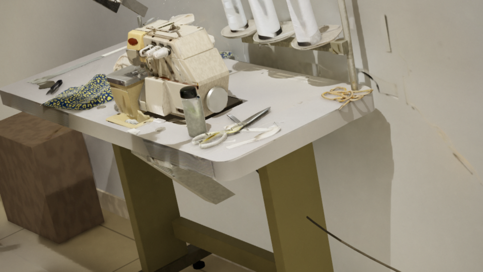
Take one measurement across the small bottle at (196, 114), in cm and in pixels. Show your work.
True size ≈ 4.6 cm
Endpoints: (184, 117), (204, 113)
Size in the image = √((204 - 184)² + (117 - 113)²) = 20 px
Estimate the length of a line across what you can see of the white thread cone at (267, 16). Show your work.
True size ≈ 5.8 cm
Endpoints: (254, 20), (276, 14)
Size in the image = √((276 - 254)² + (20 - 14)²) = 23 px
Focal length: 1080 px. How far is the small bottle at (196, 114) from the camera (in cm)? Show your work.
Depth = focal length × true size / size in the image = 1080 × 4.6 / 20 = 248.4 cm
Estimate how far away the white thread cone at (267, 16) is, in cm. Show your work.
Depth = focal length × true size / size in the image = 1080 × 5.8 / 23 = 272.3 cm
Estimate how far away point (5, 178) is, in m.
4.040
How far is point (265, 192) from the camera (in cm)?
272.8
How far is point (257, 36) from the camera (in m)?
2.789
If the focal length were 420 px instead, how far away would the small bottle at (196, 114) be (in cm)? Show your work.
Depth = focal length × true size / size in the image = 420 × 4.6 / 20 = 96.6 cm
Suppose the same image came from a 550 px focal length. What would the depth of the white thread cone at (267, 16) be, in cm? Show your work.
Depth = focal length × true size / size in the image = 550 × 5.8 / 23 = 138.7 cm
